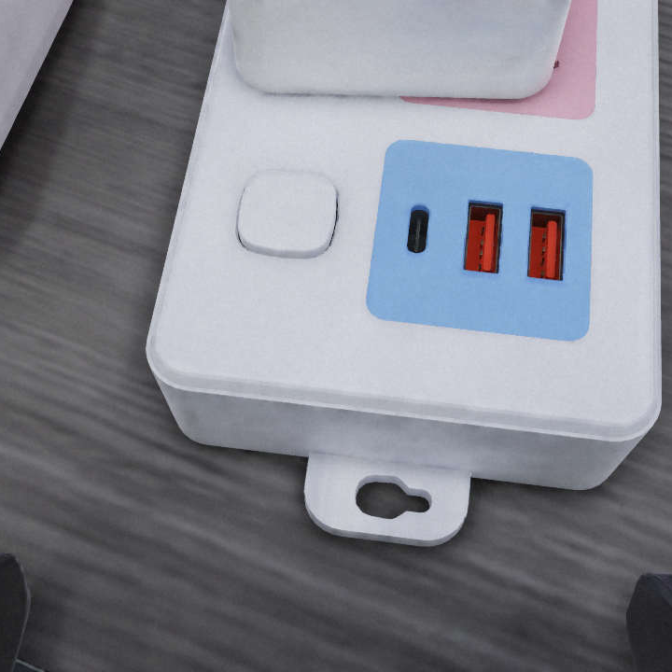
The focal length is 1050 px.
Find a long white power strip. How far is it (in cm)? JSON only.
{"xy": [515, 321], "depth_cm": 15.9}
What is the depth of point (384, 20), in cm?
16.1
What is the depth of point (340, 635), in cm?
16.8
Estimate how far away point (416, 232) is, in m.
0.169
